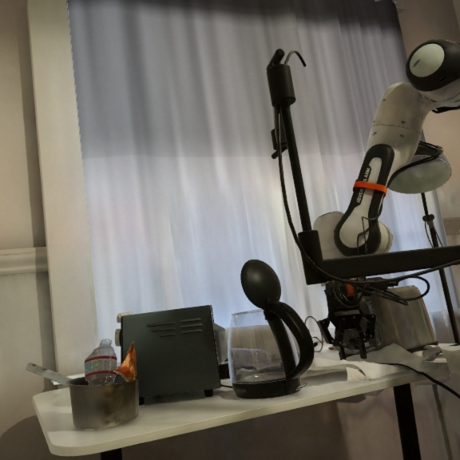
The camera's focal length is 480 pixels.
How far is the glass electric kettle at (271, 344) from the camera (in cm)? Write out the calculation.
True size ≈ 27.3 cm
Opposite edges: (271, 267), (271, 397)
Apparent size = 397 - 267 = 130 px
Depth = focal length * true size / apparent size = 480 * 27.3 / 130 = 100.8 cm
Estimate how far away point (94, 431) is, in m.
0.896
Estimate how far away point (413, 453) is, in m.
1.433
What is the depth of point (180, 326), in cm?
110.0
